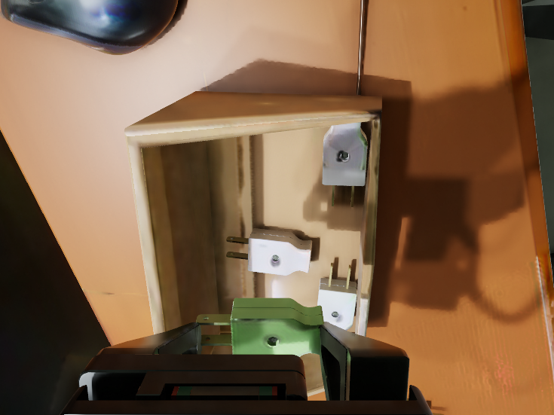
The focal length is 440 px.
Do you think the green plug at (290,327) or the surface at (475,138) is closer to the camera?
green plug at (290,327)

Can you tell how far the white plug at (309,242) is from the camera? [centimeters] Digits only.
31.1

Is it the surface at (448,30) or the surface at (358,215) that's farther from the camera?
surface at (358,215)

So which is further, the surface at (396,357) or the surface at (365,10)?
surface at (365,10)

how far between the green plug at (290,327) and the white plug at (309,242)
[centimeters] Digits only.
11.3

